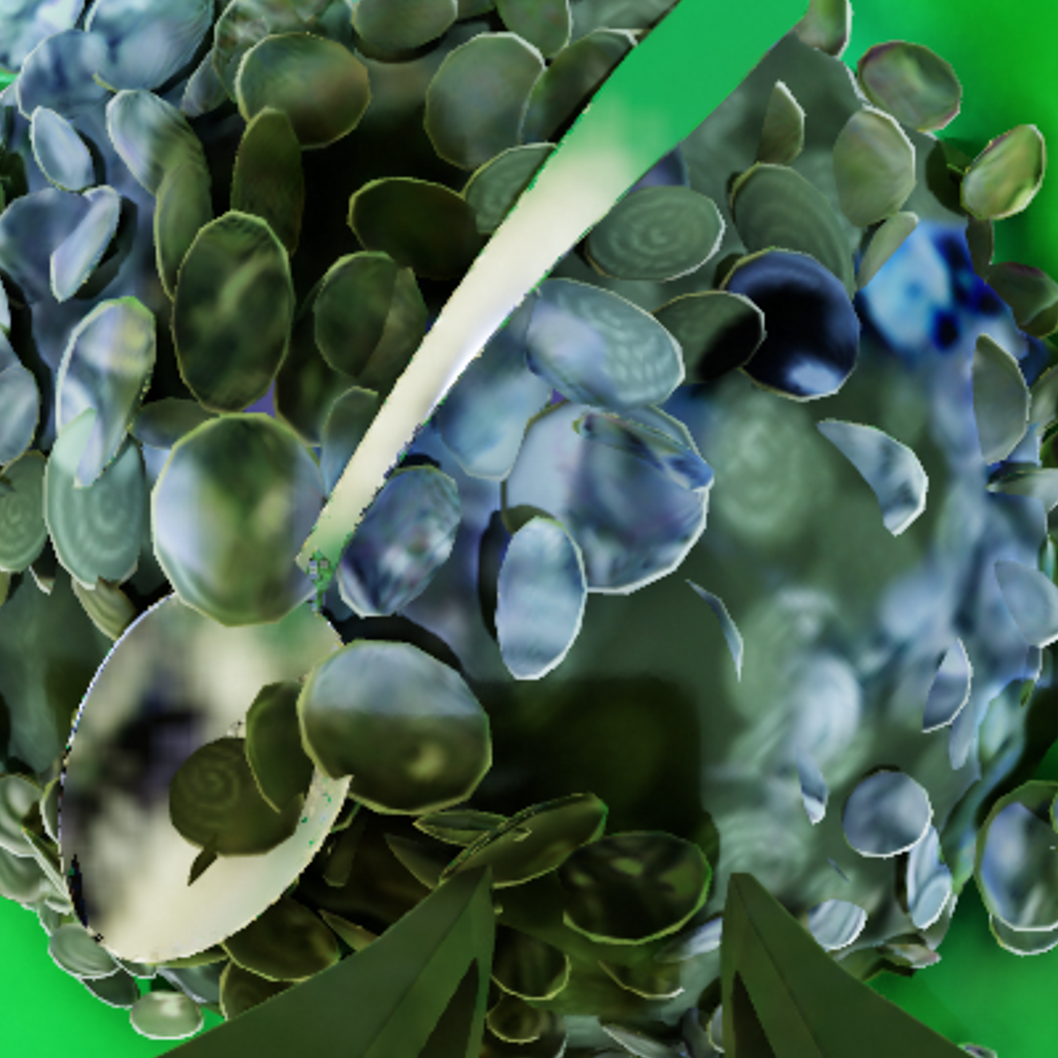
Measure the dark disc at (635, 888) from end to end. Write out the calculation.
Actual span: about 2.2 cm
Opposite edges: (569, 898), (711, 877)
Apparent span = sqrt((711 - 569)^2 + (898 - 877)^2) = 144 px
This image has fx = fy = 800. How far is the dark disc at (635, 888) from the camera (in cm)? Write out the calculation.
Distance from the camera = focal length * actual span / apparent span = 800 * 2.2 / 144 = 12.2 cm
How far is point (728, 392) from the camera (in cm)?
10.6
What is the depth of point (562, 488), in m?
0.098
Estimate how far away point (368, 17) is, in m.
0.087
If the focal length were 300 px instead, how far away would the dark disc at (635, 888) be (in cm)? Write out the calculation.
Distance from the camera = focal length * actual span / apparent span = 300 * 2.2 / 144 = 4.6 cm
